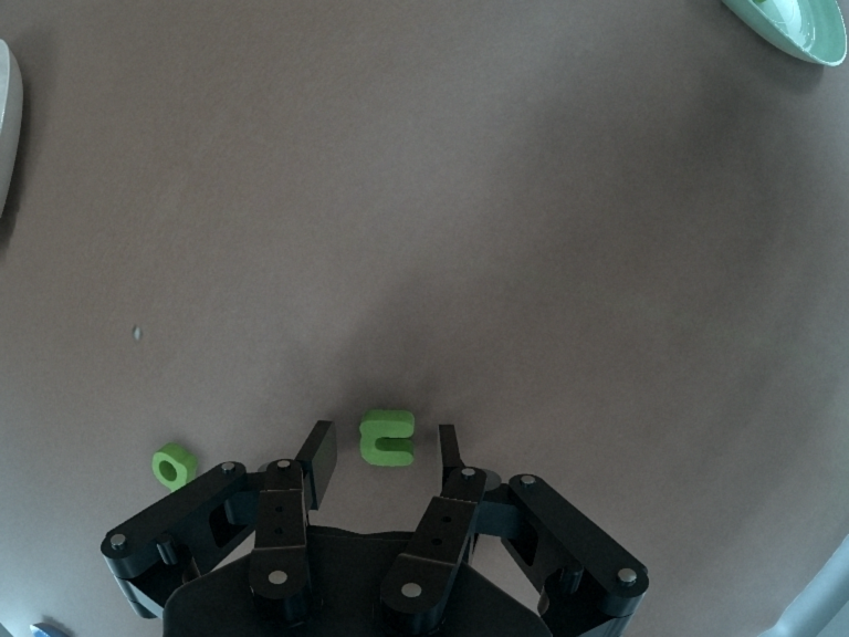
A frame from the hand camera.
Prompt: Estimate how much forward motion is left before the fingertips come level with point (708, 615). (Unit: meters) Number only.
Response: 0.005

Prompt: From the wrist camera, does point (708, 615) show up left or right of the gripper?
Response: right

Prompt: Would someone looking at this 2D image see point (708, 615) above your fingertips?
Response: no

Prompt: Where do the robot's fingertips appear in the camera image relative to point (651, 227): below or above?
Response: below

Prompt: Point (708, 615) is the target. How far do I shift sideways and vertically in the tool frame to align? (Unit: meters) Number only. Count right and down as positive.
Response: (0.283, 0.228)

